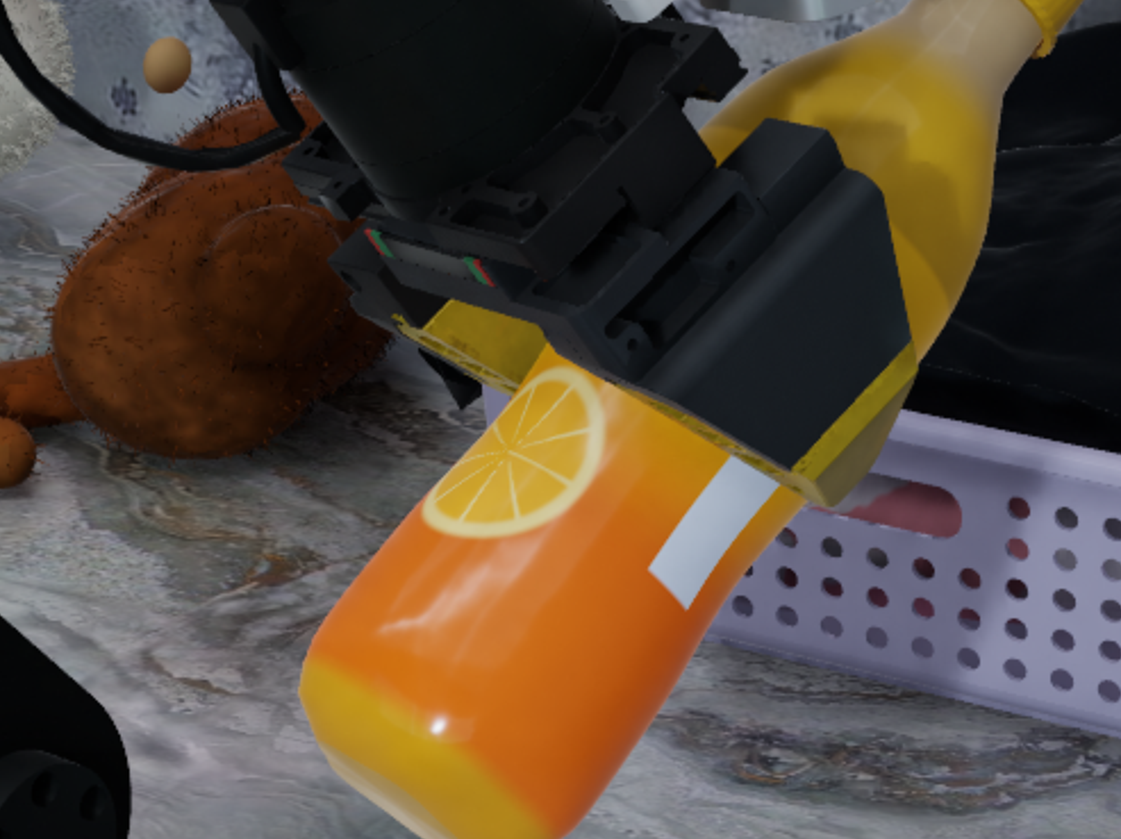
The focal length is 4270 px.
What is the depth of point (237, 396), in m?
1.27
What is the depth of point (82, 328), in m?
1.27
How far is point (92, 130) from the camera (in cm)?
78.4
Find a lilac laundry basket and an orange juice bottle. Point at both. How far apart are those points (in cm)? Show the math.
Lilac laundry basket: at (1065, 680), depth ≈ 115.9 cm
Orange juice bottle: at (487, 726), depth ≈ 81.5 cm
Difference in the image plane ≈ 13.7 cm
Depth difference = 115.9 - 81.5 = 34.4 cm
Straight-line distance = sqrt(difference in the image plane^2 + depth difference^2) = sqrt(13.7^2 + 34.4^2) = 37.0 cm
